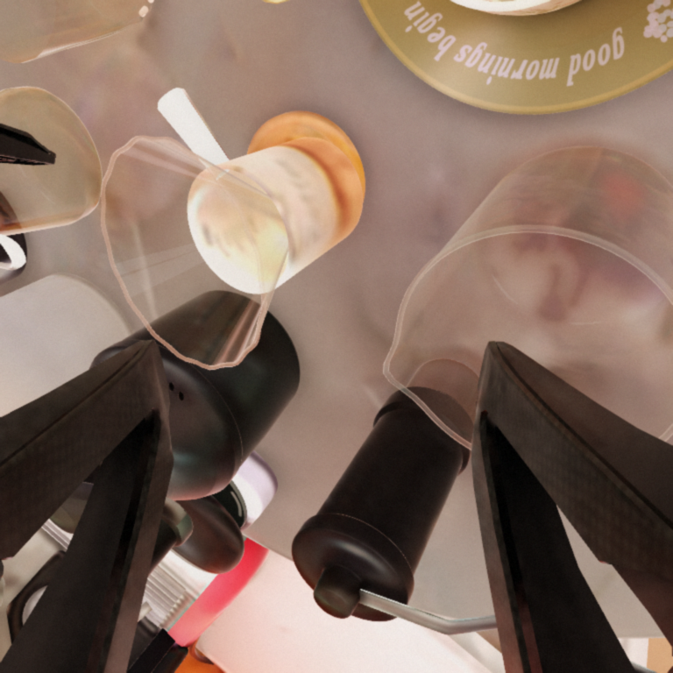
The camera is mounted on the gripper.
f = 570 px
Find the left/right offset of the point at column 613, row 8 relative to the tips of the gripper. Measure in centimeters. That's 10.8 cm to the right.
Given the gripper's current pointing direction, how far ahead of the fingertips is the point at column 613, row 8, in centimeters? About 17.0 cm along the axis.
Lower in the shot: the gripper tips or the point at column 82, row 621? The point at column 82, row 621 is lower in the shot.
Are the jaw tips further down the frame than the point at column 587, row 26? Yes.
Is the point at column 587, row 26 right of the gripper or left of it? right
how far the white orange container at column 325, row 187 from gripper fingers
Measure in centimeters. Around 18.7 cm, I'd say.
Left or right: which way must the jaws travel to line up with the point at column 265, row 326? The point at column 265, row 326? left.
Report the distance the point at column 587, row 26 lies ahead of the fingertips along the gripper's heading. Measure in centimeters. 17.3 cm forward.
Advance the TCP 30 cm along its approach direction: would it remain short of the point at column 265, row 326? no
